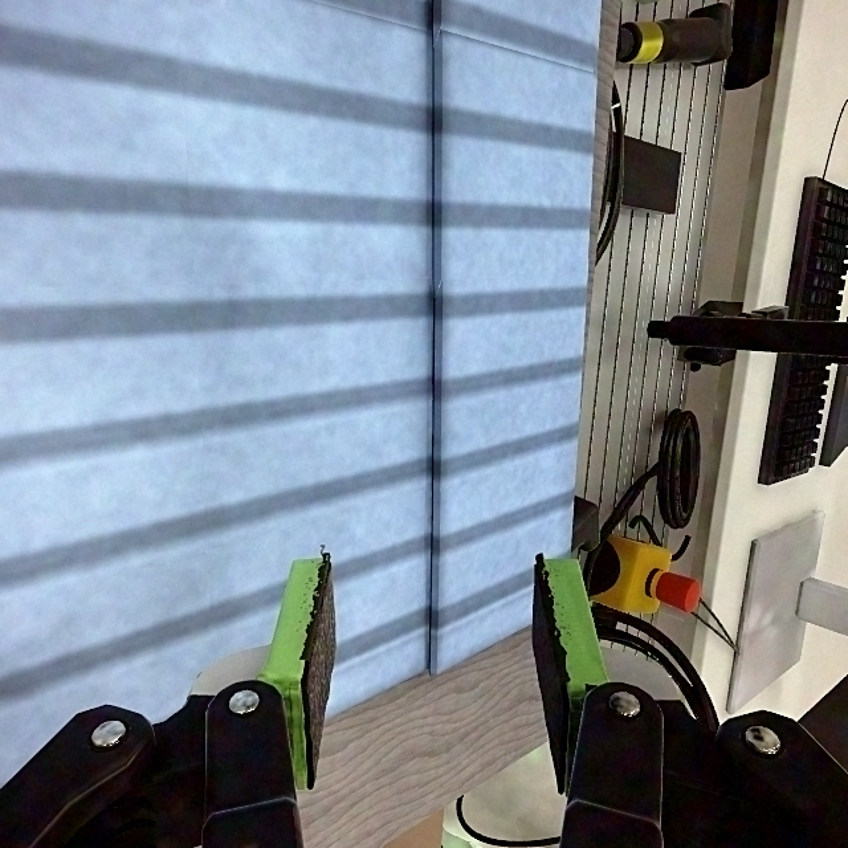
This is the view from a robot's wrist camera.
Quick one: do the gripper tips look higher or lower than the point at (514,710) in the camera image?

In the camera image, the gripper tips appear higher than the point at (514,710).

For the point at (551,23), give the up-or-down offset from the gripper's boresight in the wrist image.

Up 118 millimeters.

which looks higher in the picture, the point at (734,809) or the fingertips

The fingertips are higher in the picture.

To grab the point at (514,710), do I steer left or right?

Right.

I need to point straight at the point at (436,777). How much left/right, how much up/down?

Right 1 millimeter / down 138 millimeters.

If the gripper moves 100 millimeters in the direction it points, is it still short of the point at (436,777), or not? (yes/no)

No.

